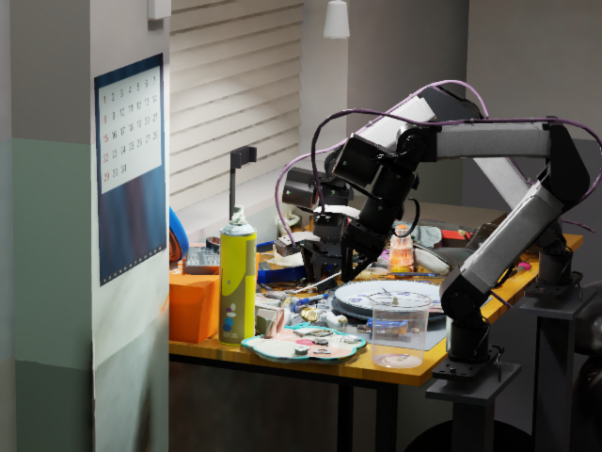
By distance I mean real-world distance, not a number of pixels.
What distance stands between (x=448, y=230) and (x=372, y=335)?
73.4cm

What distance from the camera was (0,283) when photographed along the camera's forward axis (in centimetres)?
294.1

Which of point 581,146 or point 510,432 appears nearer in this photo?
point 510,432

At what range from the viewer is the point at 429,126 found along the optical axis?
288.4cm

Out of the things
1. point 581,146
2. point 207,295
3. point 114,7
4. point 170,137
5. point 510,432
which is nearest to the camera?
point 114,7

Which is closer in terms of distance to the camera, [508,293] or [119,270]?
[119,270]

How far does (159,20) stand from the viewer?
3062 millimetres

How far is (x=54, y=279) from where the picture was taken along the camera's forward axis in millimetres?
2951

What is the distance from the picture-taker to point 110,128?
293.2cm

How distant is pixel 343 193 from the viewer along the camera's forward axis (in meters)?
3.53

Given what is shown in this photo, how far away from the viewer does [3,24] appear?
2.87m

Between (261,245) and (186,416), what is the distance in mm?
402

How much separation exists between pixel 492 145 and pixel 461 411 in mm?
445

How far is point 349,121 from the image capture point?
4.40 meters

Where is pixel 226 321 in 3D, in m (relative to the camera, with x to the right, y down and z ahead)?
(-0.132, 0.168, 3.202)

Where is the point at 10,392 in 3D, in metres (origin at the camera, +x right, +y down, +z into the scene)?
(-0.480, 0.275, 3.006)

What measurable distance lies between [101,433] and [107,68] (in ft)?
1.98
